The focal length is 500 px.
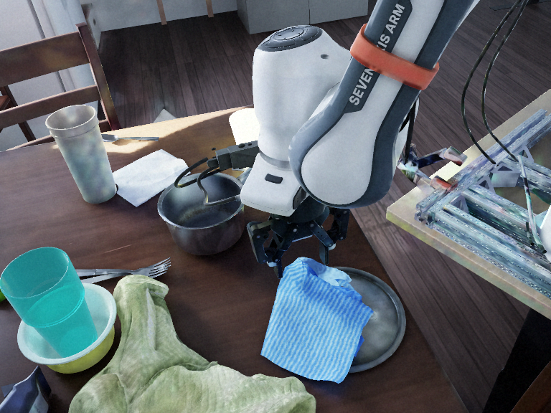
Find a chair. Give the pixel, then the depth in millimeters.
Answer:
(23, 59), 1213 millimeters

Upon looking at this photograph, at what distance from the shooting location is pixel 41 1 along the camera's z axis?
2.066 m

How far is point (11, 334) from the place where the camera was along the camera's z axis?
0.765 metres

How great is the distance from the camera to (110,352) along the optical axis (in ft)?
2.386

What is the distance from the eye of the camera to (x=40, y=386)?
65.5 cm

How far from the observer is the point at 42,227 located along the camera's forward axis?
955 mm

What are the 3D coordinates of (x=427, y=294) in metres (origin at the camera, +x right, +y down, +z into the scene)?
(0.524, 0.302, 1.702)

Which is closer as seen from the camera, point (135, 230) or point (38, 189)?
point (135, 230)

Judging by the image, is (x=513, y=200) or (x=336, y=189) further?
(x=513, y=200)

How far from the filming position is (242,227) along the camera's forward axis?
87.7cm

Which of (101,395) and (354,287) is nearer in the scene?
(101,395)

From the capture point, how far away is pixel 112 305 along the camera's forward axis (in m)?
0.716

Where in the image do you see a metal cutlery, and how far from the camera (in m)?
(90, 272), 0.845 m

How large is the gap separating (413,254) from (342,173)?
4.929 feet

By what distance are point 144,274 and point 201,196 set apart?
0.189m

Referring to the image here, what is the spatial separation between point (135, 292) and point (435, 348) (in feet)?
3.700

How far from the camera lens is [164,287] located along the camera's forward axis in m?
0.771

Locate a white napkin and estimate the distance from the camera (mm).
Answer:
(161,166), 1070 mm

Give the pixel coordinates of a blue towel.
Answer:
(312, 314)

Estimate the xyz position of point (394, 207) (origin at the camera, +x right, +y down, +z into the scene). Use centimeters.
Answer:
(21.8, 0.2, 90.3)

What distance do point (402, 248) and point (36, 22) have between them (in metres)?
1.788

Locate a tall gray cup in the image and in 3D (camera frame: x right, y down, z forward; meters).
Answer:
(80, 160), at (-0.363, -0.086, 0.924)

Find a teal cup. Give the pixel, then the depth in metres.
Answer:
[46,280], 0.697 metres
